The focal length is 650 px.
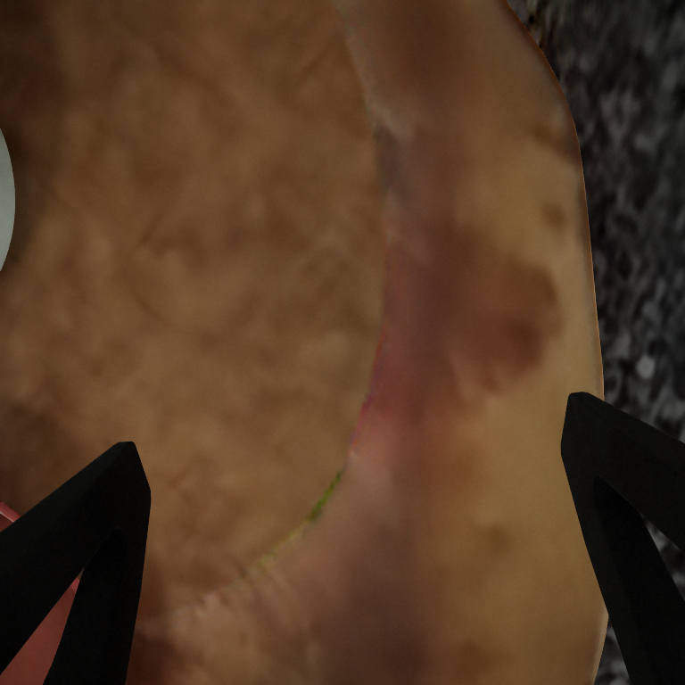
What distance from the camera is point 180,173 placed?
24.0 cm

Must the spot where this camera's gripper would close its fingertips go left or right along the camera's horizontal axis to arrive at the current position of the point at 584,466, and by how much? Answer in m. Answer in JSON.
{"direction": "right", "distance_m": 0.038}

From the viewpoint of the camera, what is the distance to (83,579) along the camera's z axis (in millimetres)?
103

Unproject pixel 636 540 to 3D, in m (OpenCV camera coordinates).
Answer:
(0.045, 0.030, 0.099)

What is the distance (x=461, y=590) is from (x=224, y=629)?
9.2 cm

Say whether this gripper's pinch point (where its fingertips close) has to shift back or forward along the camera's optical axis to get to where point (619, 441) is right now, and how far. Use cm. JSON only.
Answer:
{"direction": "back", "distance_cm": 2.5}

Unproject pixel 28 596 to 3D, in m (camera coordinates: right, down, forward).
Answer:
(-0.037, 0.030, 0.077)

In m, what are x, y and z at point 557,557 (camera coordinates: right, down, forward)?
(0.075, 0.074, 0.224)

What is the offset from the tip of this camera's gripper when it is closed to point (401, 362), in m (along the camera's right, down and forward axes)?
(0.019, -0.011, 0.112)

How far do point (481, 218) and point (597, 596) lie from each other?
0.135m

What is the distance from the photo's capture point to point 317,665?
0.798 feet

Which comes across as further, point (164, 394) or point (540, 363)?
point (164, 394)

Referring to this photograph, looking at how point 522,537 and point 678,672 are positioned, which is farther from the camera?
point 522,537

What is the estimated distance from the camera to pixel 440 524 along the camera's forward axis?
23.1 cm

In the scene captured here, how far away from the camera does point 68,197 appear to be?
251mm

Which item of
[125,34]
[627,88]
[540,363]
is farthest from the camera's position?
[627,88]

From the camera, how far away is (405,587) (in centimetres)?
23.5

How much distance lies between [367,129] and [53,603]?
0.601 ft

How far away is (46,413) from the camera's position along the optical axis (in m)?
0.259

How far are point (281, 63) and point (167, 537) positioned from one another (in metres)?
0.182

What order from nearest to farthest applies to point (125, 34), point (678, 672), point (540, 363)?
point (678, 672)
point (540, 363)
point (125, 34)

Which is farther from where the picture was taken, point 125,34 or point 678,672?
point 125,34

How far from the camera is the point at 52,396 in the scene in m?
0.258

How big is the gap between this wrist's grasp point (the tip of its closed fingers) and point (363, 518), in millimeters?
128

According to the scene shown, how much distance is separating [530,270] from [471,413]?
0.053 m

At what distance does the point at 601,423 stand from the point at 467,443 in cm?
13.1

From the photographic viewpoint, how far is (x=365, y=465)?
234 millimetres
